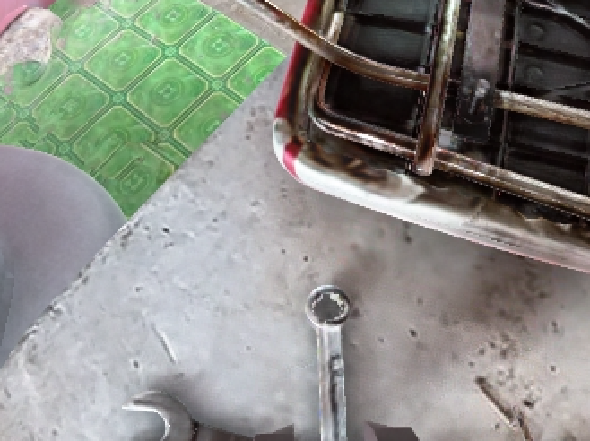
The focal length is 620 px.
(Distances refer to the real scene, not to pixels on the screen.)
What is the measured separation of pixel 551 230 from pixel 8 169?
0.746 meters

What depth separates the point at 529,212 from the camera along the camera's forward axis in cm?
23.1

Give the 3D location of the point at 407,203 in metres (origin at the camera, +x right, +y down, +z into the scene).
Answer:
(0.041, -0.006, 0.225)

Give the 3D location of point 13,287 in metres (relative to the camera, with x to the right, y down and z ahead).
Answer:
(-0.347, 0.084, 0.707)

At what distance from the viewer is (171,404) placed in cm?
23.1

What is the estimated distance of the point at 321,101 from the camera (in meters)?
0.233

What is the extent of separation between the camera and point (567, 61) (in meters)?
0.243

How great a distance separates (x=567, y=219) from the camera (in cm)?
22.9

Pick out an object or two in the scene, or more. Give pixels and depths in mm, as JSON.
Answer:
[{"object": "open end wrench", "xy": [201, 438], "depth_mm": 227}]

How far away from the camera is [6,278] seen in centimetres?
70.5

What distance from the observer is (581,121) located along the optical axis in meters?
0.218

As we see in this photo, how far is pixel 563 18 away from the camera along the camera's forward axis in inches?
9.63
